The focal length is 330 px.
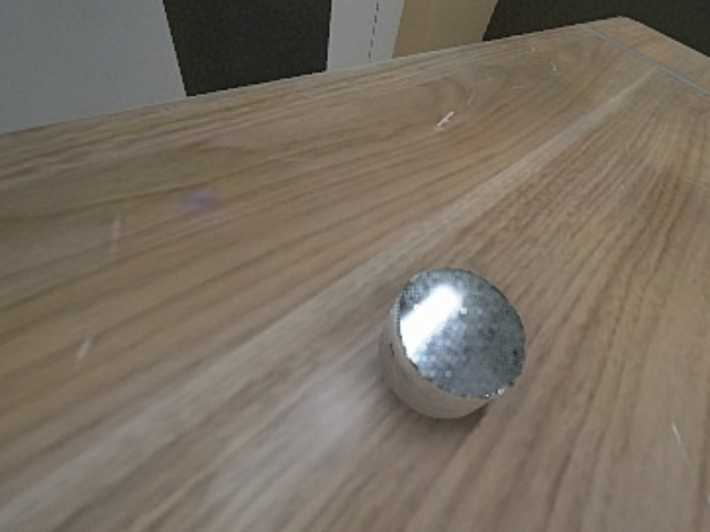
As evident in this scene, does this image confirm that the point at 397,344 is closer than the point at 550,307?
Yes

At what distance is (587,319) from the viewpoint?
109 mm

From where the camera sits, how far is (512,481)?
7.9 cm

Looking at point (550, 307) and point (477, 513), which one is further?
point (550, 307)

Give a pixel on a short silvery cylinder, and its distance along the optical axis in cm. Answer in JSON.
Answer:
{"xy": [438, 346], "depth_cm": 7.6}

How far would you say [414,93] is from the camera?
0.184 m

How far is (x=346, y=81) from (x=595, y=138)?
16.2 centimetres

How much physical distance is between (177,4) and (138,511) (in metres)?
0.508

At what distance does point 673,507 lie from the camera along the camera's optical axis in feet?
0.257

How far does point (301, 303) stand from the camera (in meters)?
0.100

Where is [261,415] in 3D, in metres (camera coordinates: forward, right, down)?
(0.083, -0.019, 0.034)

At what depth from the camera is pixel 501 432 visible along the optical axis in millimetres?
85

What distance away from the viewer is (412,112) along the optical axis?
0.562 feet

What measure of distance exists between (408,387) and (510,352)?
0.086ft

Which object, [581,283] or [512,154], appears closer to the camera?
[581,283]

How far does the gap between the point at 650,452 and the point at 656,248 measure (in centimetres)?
9.9

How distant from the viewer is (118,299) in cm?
9.5

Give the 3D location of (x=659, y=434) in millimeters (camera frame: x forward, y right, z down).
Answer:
(88, 91, 50)
